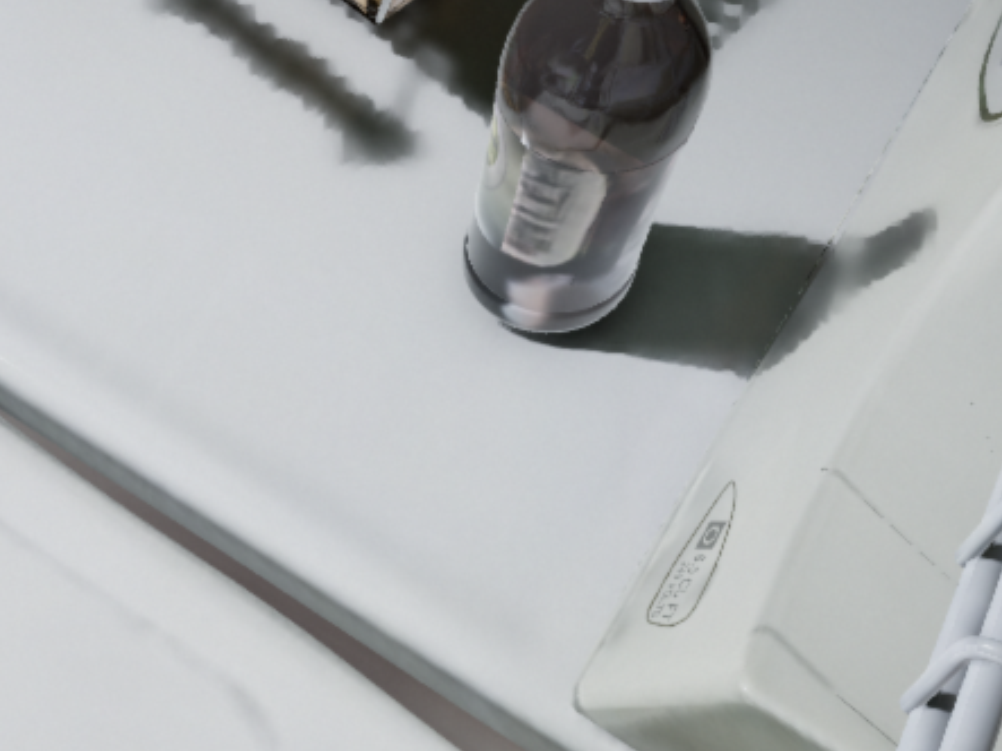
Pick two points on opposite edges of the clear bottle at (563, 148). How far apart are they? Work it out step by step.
True span ≈ 6.1 cm
Edges: (491, 131), (671, 175)
Apparent span = √((671 - 491)² + (175 - 131)²) = 185 px
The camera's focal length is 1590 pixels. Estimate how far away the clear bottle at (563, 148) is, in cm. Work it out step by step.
Distance from the camera = focal length · true span / apparent span = 1590 · 6.1 / 185 = 52.4 cm
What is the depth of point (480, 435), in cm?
55.4
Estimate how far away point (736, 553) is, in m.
0.493
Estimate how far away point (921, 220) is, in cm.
58.4
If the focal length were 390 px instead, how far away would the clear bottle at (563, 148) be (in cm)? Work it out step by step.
Distance from the camera = focal length · true span / apparent span = 390 · 6.1 / 185 = 12.9 cm
